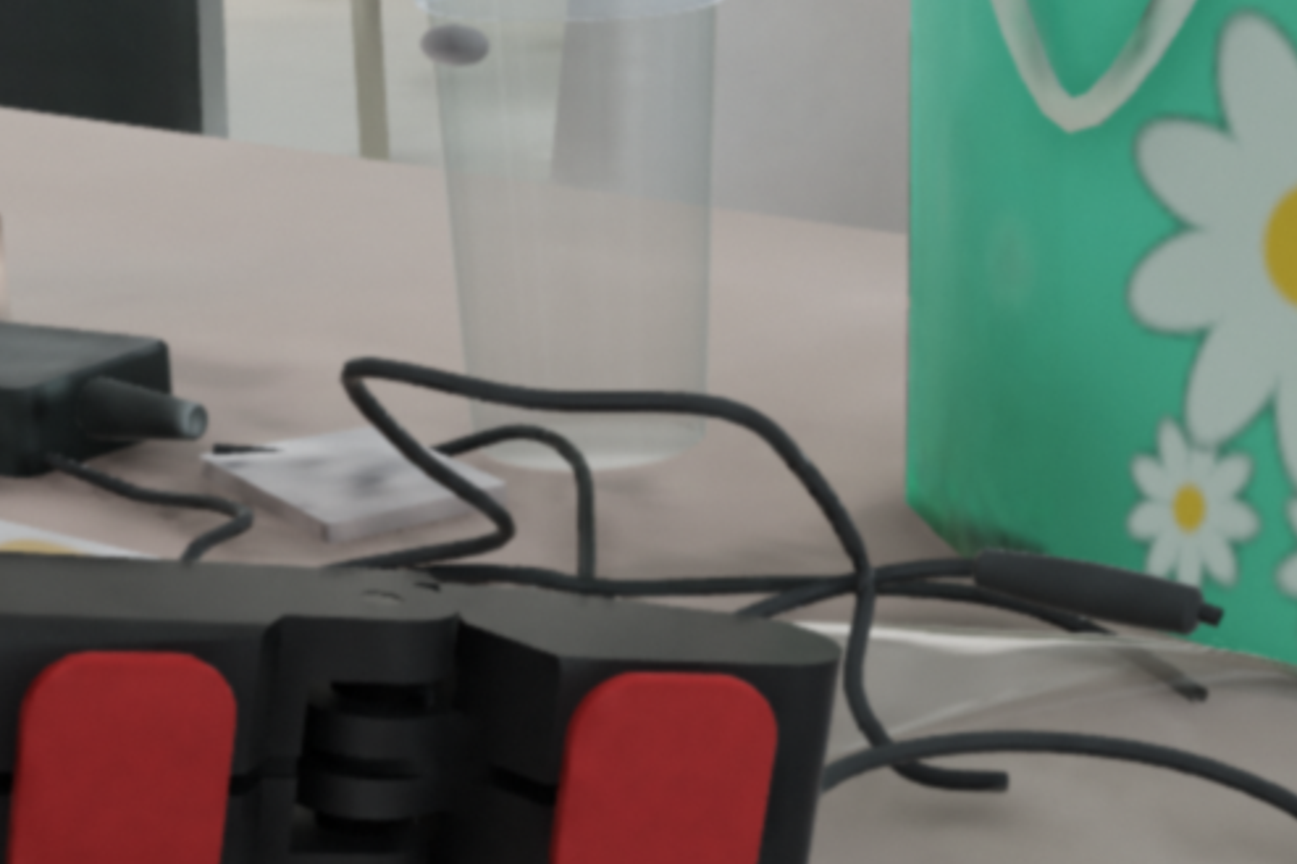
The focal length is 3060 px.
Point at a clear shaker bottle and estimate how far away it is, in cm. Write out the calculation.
Location: (534, 127)
Endpoints: (446, 198), (711, 198)
Size in pixels = 711 - 446 = 265 px
Real size ~ 7.5 cm
Distance from the camera = focal length * real size / size in pixels = 3060 * 7.5 / 265 = 86.6 cm
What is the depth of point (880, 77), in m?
1.363
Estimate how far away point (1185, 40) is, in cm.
69.4
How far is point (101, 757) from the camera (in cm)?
37.6
